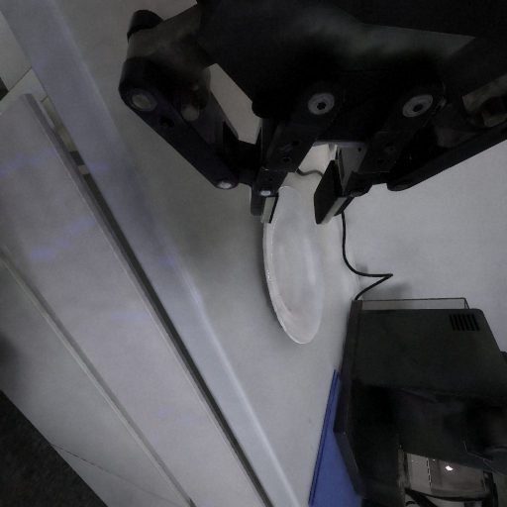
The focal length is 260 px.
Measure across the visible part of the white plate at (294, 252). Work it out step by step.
Real size ≈ 17.9 cm
Edges: (284, 187), (303, 343)
Size in the image = sqrt((303 - 284)^2 + (343 - 187)^2) = 157 px
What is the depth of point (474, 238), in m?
0.602
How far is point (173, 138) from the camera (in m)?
0.087
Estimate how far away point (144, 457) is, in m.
0.420
